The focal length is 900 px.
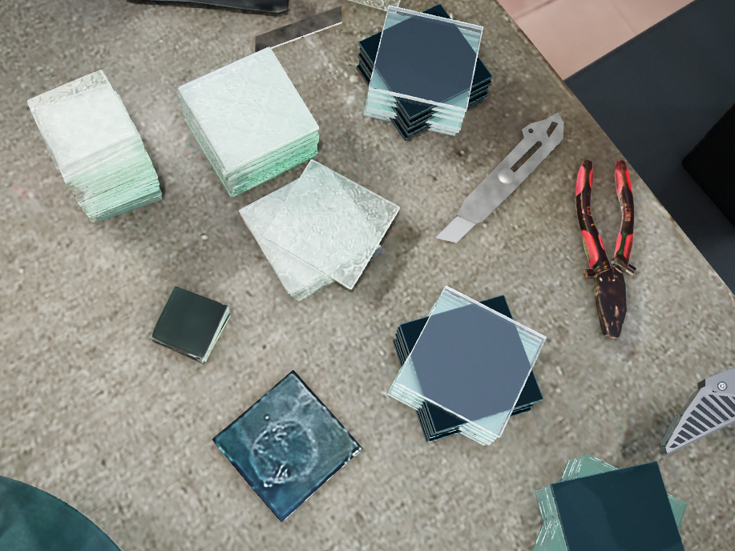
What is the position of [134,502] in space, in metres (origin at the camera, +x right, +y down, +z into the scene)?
(-0.191, 0.186, 0.734)

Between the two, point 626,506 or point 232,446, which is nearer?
point 626,506

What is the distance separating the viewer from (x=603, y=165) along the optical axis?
870 millimetres

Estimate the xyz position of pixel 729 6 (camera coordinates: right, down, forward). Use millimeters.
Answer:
(602, -448, 1490)

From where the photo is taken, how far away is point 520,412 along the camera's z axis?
767 mm

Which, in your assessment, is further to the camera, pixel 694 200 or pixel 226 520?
pixel 694 200

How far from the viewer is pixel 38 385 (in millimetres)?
759

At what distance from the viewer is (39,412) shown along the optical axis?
752 millimetres

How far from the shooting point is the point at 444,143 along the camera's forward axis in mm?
865

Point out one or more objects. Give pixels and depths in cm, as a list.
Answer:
- single dark glass tile [276,443]: 75.3 cm

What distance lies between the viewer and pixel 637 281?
833mm

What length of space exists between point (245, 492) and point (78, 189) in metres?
0.286

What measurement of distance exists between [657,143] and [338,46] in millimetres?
693

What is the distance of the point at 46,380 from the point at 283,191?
26.3 cm

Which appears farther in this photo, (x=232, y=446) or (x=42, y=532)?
(x=232, y=446)

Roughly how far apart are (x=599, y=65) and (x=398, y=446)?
89.1 cm

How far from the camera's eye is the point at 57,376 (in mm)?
763

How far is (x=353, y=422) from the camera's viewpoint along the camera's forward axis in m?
0.769
